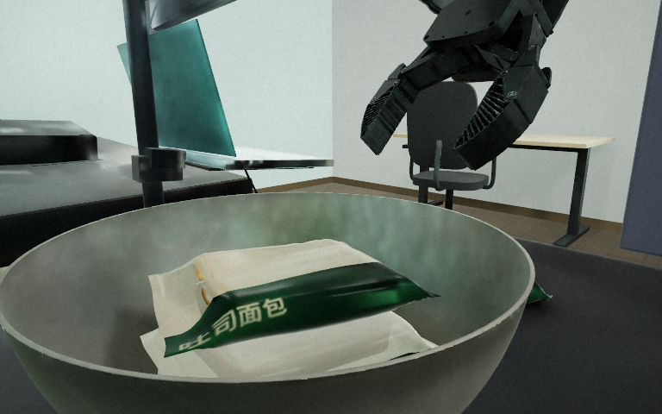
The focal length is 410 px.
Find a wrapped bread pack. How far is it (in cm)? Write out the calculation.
Location: (283, 289)
Edges: (155, 311), (388, 267)
Size in pixels = √((388 - 155)² + (311 - 267)²) = 237 px
Physical size ≈ 13.9 cm
Distance = focal length × physical size / size in pixels = 410 × 13.9 / 237 = 24.0 cm
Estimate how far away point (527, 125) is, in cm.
28.1
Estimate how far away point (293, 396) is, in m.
0.124
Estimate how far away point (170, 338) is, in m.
0.206
